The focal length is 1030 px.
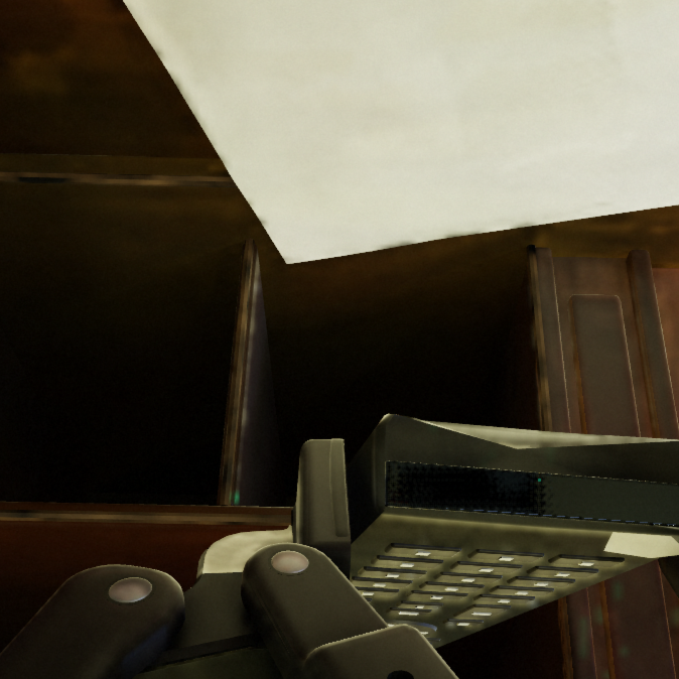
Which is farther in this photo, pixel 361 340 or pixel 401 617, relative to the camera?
pixel 361 340

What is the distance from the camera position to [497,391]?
1.596 ft

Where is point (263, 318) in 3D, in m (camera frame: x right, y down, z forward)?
(-0.032, -0.009, 0.432)

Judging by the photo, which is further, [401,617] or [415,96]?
[415,96]

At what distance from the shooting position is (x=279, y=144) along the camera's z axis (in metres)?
0.354

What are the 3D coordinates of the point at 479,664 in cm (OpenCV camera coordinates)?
(6.4, 14.8, 46.8)

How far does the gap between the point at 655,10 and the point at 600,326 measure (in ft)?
0.385

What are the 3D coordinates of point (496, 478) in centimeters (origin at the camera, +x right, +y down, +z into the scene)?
(2.2, 1.9, 14.3)

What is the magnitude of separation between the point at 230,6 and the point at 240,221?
9.7 centimetres

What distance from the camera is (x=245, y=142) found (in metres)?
0.354

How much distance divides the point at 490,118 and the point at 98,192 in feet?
0.475

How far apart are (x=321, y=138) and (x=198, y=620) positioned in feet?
0.840

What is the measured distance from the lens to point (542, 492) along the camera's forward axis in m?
0.144

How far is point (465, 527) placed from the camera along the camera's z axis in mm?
145

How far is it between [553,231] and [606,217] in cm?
2.1

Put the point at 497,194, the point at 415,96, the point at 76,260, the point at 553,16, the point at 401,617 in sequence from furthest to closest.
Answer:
the point at 76,260, the point at 497,194, the point at 415,96, the point at 553,16, the point at 401,617

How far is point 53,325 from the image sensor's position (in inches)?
17.94

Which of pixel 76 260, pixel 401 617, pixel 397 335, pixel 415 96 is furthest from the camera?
pixel 397 335

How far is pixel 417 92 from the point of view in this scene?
1.108ft

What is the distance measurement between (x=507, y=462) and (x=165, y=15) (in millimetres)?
211

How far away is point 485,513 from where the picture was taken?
0.141 meters

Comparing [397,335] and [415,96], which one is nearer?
[415,96]

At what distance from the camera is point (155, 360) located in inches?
18.81
